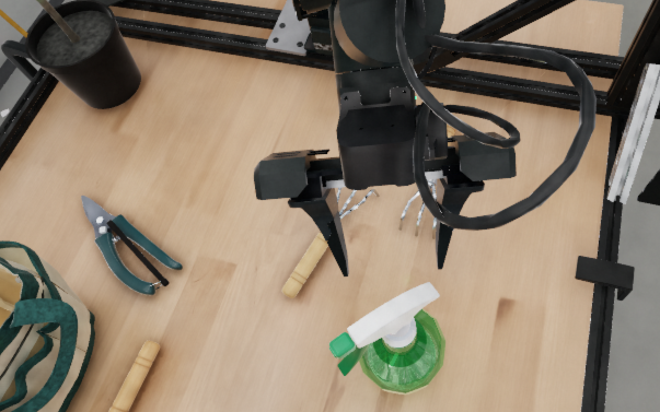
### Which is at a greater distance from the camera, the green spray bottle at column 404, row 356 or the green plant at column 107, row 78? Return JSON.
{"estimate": "green plant"}

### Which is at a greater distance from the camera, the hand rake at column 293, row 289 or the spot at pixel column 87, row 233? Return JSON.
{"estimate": "spot at pixel column 87, row 233"}

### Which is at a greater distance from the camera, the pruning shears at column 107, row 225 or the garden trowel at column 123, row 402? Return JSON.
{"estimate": "pruning shears"}

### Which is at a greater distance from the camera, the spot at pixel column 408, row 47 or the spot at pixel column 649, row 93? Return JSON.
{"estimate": "spot at pixel column 649, row 93"}

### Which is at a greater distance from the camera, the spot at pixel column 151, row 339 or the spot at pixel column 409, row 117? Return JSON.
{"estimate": "spot at pixel column 151, row 339"}

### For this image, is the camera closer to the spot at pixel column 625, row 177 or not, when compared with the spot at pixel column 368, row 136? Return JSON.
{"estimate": false}

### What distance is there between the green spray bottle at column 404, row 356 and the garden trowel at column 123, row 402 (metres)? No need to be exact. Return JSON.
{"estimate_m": 0.28}

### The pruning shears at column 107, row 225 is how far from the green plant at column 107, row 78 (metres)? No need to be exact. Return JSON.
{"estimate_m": 0.19}

